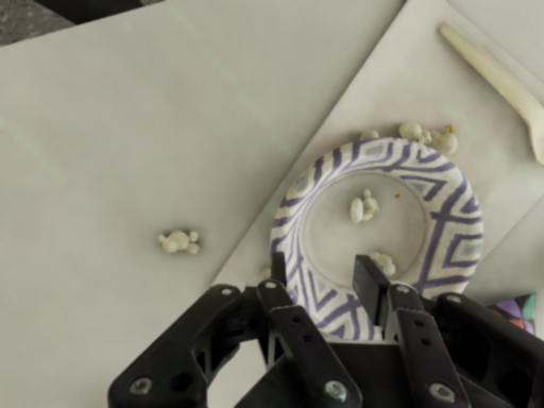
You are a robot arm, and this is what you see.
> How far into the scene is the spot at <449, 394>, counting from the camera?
approx. 2.7 inches
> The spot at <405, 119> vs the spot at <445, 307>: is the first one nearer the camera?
no
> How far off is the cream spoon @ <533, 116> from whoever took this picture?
approx. 7.9 inches
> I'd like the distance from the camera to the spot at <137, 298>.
approx. 9.6 inches
